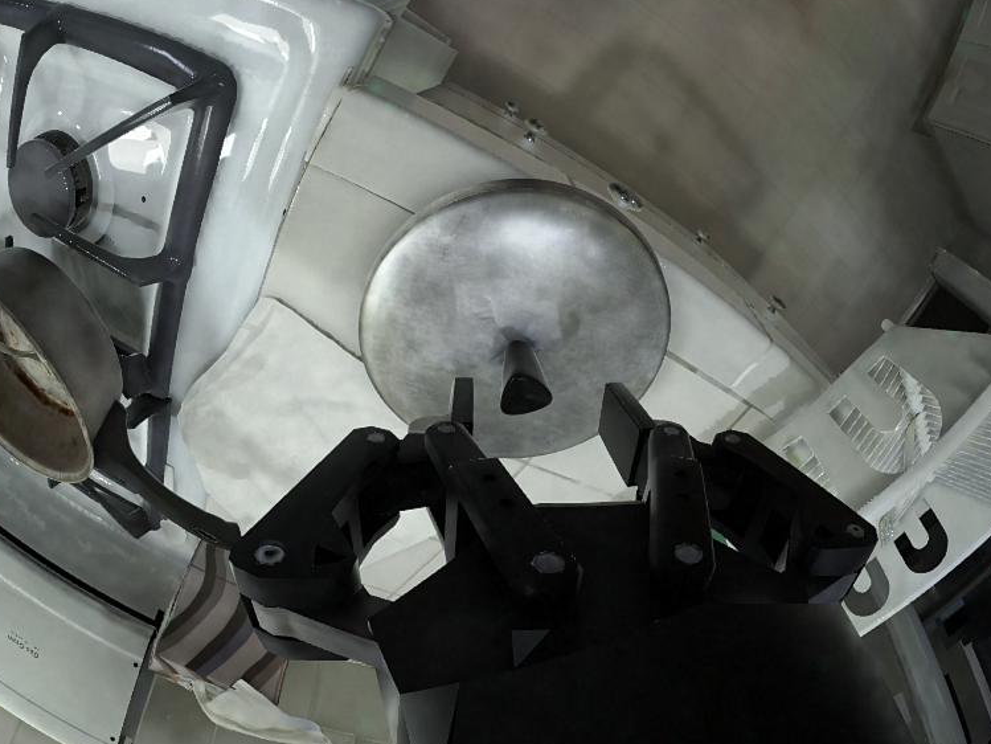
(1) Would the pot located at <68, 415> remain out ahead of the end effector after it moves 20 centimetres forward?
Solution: Nope
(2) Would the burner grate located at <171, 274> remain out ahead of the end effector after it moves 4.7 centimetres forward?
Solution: Yep
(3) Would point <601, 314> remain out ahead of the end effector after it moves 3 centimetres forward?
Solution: Yep
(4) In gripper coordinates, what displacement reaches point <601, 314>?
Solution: Right by 3.5 centimetres; up by 2.2 centimetres; forward by 4.5 centimetres
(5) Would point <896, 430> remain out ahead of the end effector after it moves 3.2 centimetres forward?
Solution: Yep
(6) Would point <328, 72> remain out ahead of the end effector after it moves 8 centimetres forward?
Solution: Nope
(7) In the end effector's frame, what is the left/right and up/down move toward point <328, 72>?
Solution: Left by 8.7 centimetres; up by 13.1 centimetres
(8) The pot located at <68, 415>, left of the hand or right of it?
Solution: left
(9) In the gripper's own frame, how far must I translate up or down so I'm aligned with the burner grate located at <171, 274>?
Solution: Up by 3.8 centimetres
